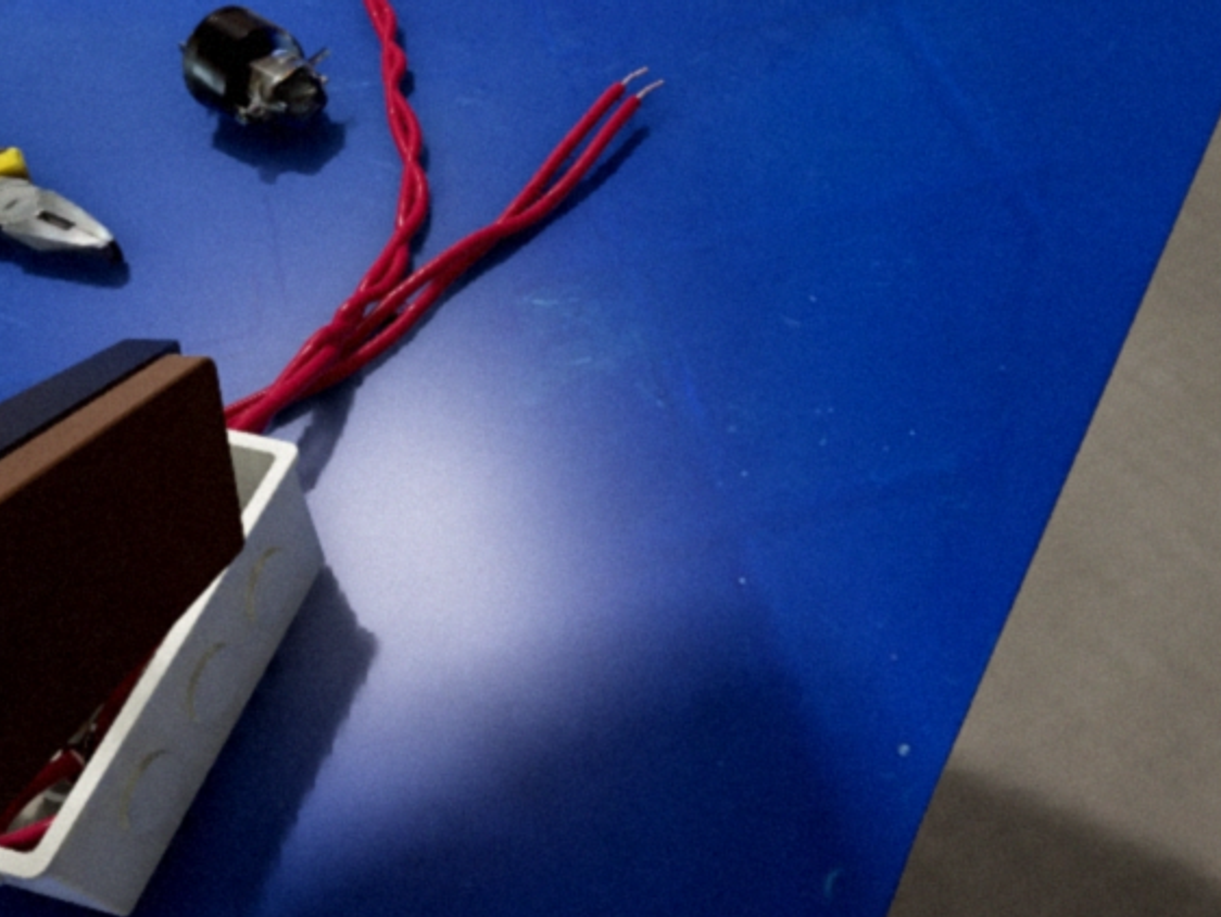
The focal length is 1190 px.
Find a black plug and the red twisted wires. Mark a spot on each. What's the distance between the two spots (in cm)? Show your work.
Black plug: pixel (272, 66), depth ≈ 41.2 cm
Red twisted wires: pixel (318, 372), depth ≈ 34.8 cm
Difference in the image plane ≈ 12.0 cm
Depth difference = 41.2 − 34.8 = 6.4 cm
Total distance = √(difference in the image plane² + depth difference²) = √(12.0² + 6.4²) = 13.6 cm
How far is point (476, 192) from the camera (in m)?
0.417
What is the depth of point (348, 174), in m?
0.422
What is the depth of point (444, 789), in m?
0.290
